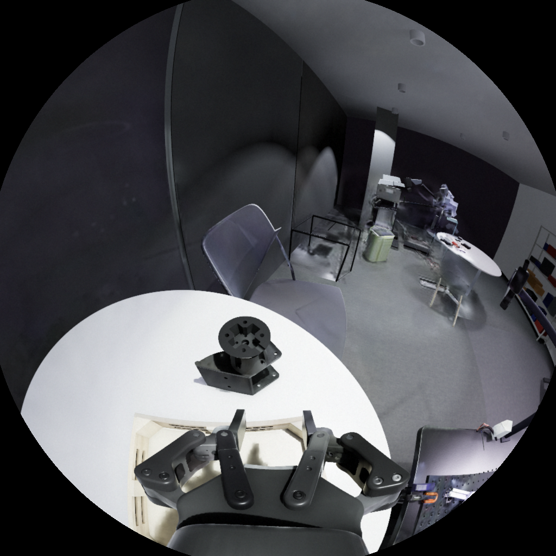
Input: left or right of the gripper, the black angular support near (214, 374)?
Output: Left
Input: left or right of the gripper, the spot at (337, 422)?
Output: Right
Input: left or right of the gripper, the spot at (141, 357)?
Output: Left
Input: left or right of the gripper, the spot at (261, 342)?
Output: Left
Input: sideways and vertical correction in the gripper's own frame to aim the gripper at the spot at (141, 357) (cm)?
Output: Left by 31.2 cm / down by 3.1 cm
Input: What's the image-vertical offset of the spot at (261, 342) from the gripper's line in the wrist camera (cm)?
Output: Up by 5.1 cm
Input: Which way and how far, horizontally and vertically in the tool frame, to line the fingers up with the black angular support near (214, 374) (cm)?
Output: Left by 10.2 cm / down by 1.8 cm
